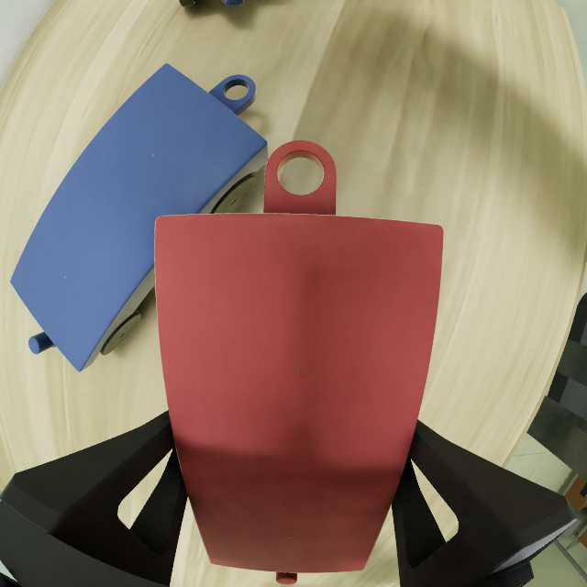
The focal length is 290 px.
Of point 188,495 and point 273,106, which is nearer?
point 188,495

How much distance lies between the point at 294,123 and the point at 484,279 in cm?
16.2

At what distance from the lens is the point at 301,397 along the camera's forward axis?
0.07m

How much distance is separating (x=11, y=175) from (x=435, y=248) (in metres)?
0.28

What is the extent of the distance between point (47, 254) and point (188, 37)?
0.17 metres

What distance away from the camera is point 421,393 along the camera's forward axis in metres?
0.07

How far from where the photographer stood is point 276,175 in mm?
72

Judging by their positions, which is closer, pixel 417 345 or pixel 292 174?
pixel 417 345

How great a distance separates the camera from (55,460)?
41 mm

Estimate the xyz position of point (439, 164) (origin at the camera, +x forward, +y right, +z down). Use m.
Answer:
(0.156, 0.095, -0.083)

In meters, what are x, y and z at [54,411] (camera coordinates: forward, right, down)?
(0.168, -0.202, 0.099)

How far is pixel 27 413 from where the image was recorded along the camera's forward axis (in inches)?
6.59

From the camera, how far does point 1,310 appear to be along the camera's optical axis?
0.15 metres

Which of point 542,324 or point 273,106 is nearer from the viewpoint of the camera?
point 273,106

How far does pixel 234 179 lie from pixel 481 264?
0.544 ft

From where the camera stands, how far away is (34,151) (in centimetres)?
13.6

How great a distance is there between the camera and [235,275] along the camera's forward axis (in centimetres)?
6.6
